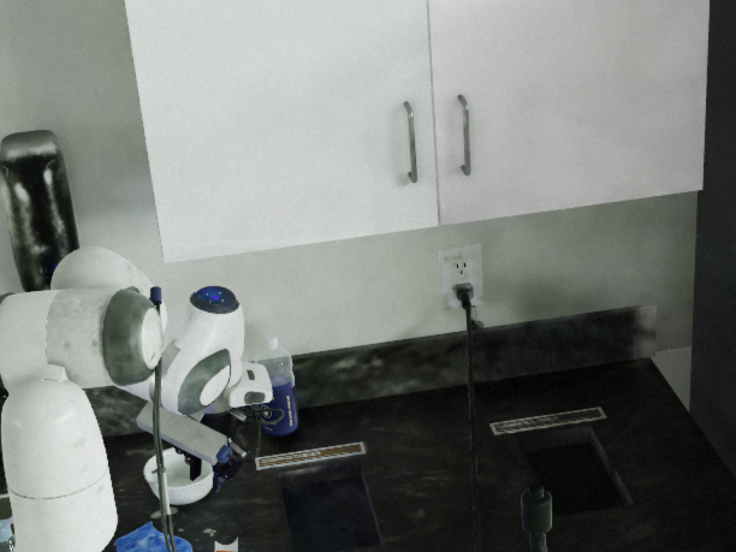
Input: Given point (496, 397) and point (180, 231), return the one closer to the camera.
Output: point (180, 231)
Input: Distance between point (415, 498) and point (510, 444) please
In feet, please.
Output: 0.7
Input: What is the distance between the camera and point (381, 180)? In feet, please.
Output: 6.7
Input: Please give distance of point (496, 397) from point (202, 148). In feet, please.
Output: 2.7
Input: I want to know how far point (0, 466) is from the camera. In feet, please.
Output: 8.0
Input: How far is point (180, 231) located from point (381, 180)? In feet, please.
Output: 1.0
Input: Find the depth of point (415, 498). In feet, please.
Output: 7.5
